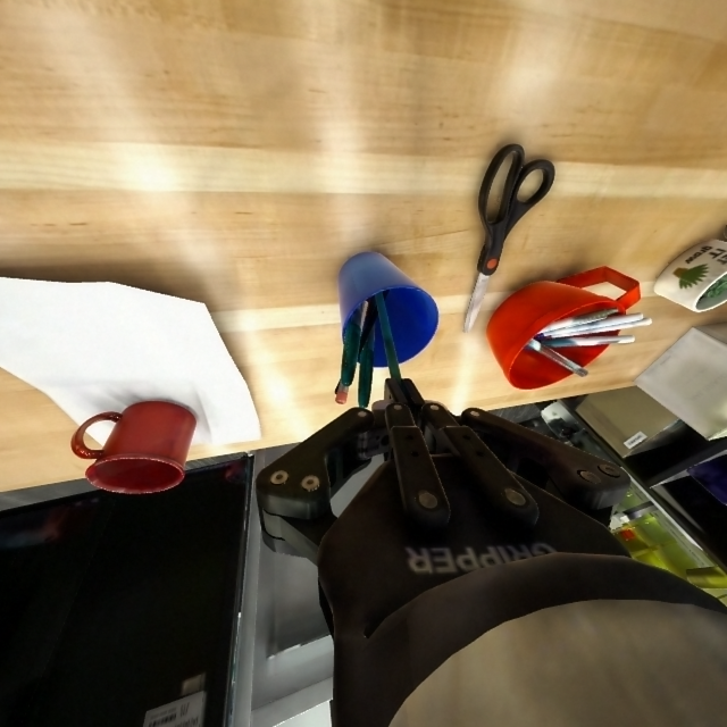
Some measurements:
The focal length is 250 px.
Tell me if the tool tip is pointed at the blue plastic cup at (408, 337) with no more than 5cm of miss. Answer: Yes.
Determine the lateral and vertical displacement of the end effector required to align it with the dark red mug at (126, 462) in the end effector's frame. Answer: Left by 31.1cm, down by 15.0cm.
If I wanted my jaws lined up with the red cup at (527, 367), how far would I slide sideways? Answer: Right by 23.3cm.
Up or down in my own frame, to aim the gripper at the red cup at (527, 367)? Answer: Down.
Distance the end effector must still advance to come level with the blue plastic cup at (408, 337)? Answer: 8.2cm.
